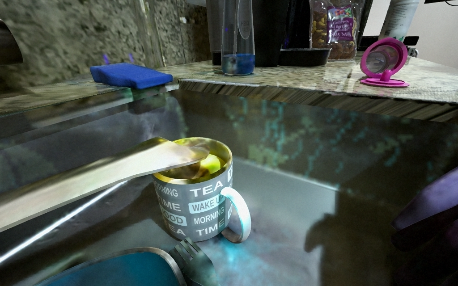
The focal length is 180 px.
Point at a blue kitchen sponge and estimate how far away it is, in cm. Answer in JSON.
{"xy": [150, 77], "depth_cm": 25.3}
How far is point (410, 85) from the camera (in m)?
0.231
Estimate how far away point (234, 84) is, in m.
0.267
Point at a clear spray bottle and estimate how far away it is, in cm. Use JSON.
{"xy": [233, 52], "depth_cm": 30.3}
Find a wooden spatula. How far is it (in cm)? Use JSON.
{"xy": [48, 193], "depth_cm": 10.3}
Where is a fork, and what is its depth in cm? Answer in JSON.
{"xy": [202, 269], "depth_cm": 13.4}
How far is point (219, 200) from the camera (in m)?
0.182
